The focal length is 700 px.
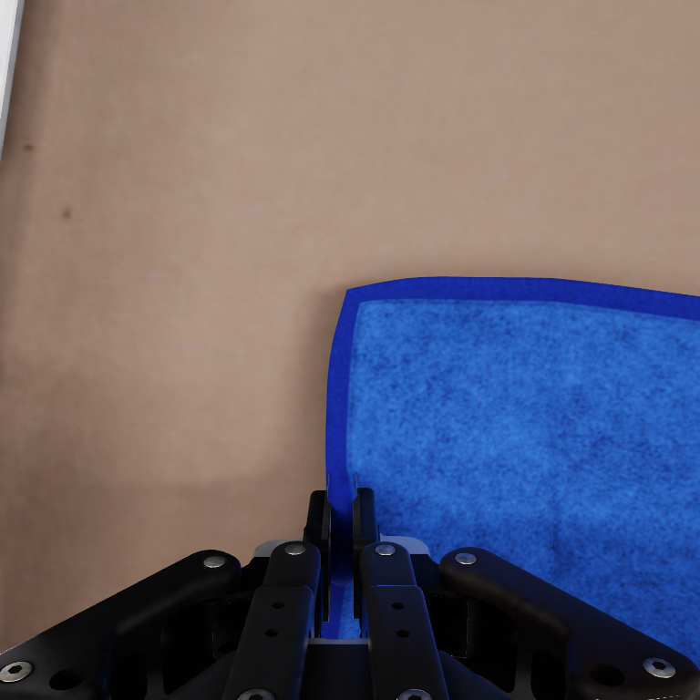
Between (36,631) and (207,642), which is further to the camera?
(36,631)

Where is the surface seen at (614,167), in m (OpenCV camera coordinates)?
(0.081, -0.056, 0.214)

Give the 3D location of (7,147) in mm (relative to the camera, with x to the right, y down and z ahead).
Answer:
(-107, -63, 219)

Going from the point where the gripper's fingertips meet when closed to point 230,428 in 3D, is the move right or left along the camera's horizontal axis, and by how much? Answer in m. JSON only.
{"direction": "left", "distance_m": 0.038}

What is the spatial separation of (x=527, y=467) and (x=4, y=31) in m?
0.21

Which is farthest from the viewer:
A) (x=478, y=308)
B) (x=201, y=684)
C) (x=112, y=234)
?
(x=112, y=234)

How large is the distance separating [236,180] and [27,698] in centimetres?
15.2

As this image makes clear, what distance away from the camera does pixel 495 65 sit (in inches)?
8.23

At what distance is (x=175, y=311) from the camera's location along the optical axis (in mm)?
228

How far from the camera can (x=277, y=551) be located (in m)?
0.17

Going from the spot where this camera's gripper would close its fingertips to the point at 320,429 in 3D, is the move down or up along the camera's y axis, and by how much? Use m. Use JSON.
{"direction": "up", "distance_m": 0.025}

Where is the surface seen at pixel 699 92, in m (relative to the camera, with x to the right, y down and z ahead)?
(0.104, -0.077, 0.209)

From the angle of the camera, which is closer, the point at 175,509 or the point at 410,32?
the point at 410,32

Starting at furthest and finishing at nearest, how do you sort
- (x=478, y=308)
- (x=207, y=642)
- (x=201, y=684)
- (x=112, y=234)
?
(x=112, y=234) → (x=478, y=308) → (x=207, y=642) → (x=201, y=684)

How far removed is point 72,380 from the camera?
0.23m

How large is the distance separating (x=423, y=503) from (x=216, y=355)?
82 millimetres

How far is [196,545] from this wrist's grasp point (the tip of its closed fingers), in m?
0.06

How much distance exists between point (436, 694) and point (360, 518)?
0.253 feet

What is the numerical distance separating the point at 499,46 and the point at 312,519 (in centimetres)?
14.7

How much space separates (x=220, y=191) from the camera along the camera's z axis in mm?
219

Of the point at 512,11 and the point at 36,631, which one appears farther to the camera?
the point at 36,631

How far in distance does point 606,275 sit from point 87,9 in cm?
17.8

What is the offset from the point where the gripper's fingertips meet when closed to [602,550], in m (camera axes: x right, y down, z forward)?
(0.082, 0.012, 0.010)

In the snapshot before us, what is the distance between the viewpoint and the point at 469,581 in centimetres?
15.3

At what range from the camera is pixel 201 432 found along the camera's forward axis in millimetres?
236

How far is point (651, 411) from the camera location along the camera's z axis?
204 millimetres

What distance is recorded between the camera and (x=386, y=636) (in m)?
0.13
